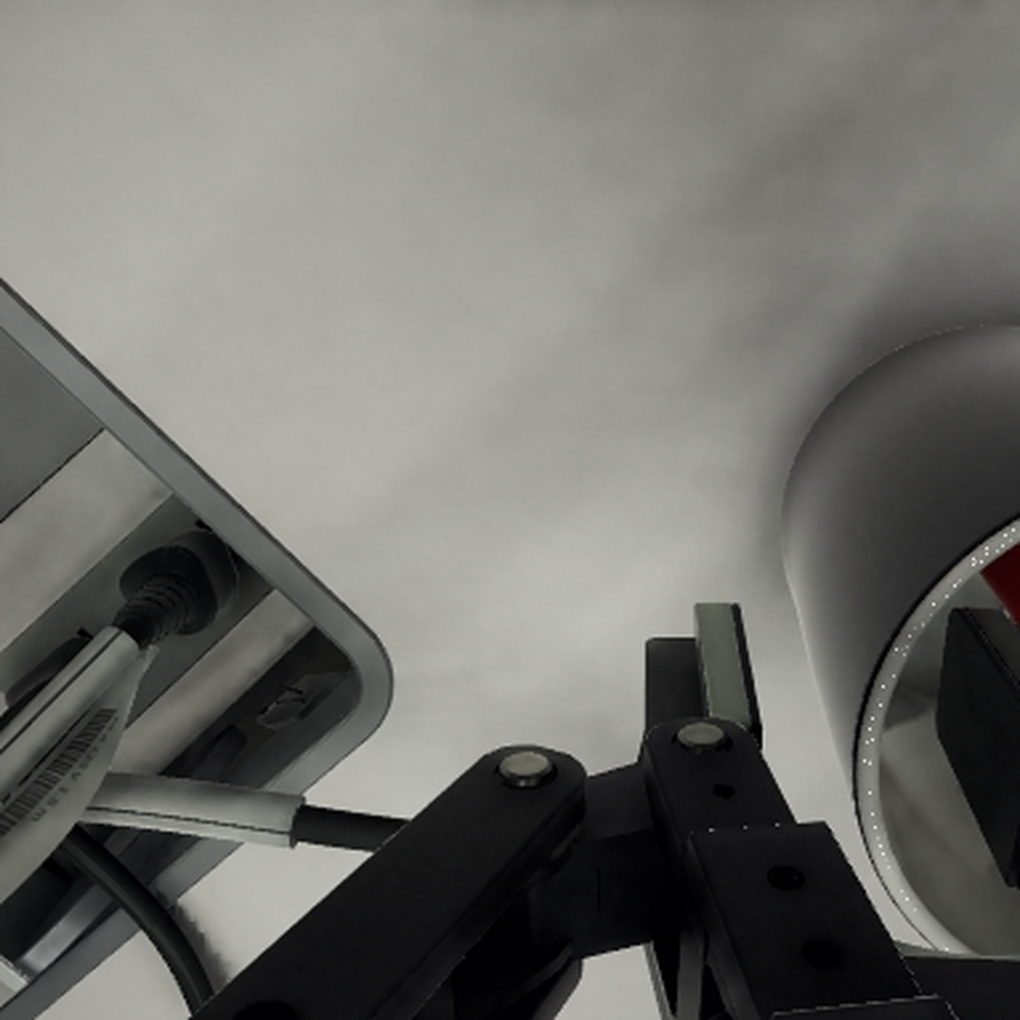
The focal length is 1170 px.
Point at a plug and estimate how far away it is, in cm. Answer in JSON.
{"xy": [168, 580], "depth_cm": 26.3}
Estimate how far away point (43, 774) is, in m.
0.212
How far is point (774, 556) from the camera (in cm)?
24.4
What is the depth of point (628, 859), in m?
0.119
